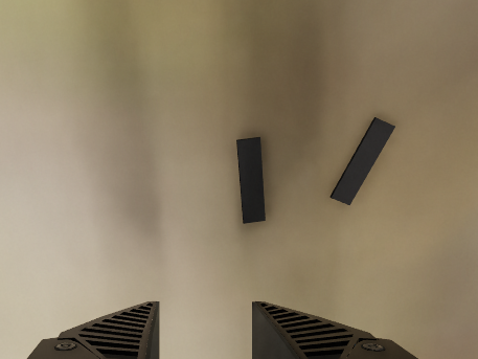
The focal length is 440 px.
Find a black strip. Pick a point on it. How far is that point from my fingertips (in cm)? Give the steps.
Where the fingertips would meet: at (205, 339), depth ≈ 15.8 cm
Black strip: at (254, 170), depth ≈ 18.7 cm
Forward = object depth - fingertip depth = 18.7 - 15.8 = 2.9 cm
Right of the fingertips ≈ 2.3 cm
Down from the fingertips ≈ -6.2 cm
Straight-line distance = √(forward² + right² + down²) = √(2.9² + 2.3² + (-6.2)²) = 7.2 cm
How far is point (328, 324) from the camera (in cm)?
13.0
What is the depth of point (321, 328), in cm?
12.9
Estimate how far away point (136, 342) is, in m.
0.113
